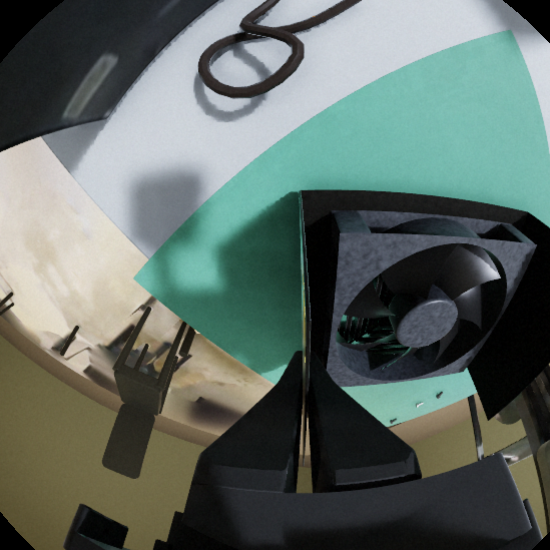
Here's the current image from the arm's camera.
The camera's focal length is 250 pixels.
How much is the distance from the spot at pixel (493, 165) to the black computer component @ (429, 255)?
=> about 0.073 m
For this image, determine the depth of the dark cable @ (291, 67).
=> about 0.065 m
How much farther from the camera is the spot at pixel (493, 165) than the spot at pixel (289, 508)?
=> about 0.062 m
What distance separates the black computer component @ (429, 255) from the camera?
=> about 0.105 m
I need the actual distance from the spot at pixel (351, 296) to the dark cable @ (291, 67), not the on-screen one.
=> about 0.099 m
